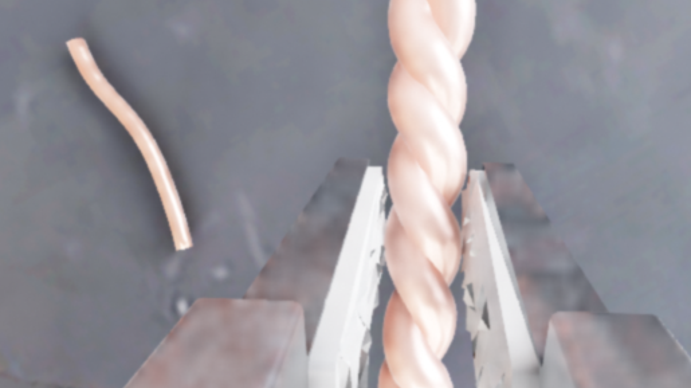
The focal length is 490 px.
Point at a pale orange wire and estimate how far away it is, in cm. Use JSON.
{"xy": [153, 159], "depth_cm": 11.1}
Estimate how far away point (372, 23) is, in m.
0.113
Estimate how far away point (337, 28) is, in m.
0.113
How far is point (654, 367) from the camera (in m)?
0.028
